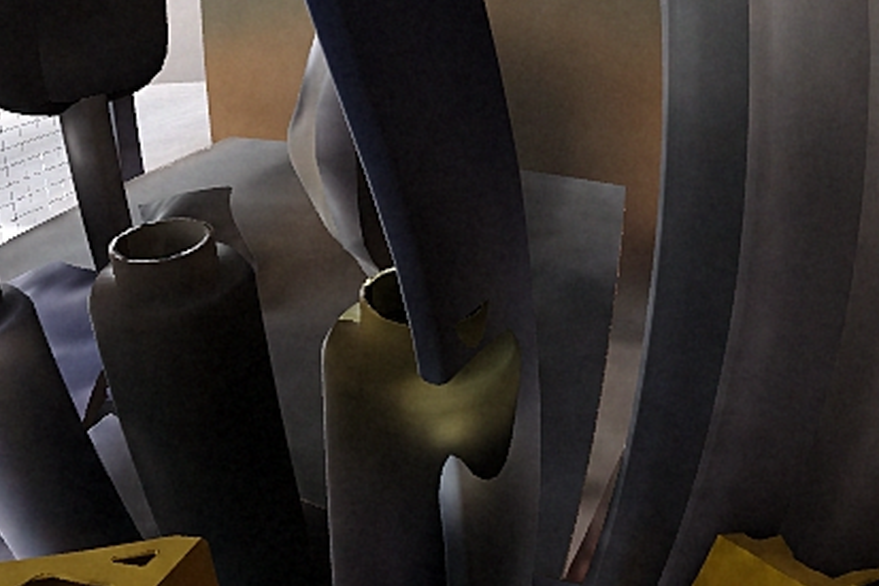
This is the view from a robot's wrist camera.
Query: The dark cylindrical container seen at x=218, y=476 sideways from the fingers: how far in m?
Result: 0.049 meters left.
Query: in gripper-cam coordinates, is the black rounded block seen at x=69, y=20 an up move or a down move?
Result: Up.
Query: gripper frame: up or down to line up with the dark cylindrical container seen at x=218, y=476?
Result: Down.
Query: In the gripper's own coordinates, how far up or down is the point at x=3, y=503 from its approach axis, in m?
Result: 0.021 meters down.
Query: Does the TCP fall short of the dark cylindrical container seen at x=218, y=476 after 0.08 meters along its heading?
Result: No.
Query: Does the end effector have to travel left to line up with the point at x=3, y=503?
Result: Yes.
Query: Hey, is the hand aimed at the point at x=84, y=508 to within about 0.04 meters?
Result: No.
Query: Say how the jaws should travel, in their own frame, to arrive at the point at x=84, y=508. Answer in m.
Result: 0.087 meters left, then 0.029 meters down, then 0.040 meters forward.
